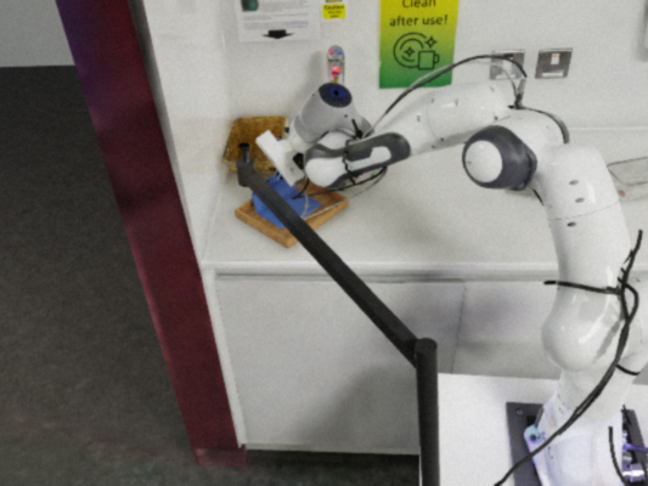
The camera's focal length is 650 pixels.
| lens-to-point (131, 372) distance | 8.0 ft |
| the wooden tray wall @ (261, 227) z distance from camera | 5.2 ft |
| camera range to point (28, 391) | 7.8 ft |
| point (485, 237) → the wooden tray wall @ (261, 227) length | 1.8 ft |
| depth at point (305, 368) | 5.9 ft |
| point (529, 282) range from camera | 5.1 ft |
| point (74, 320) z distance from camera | 8.7 ft |
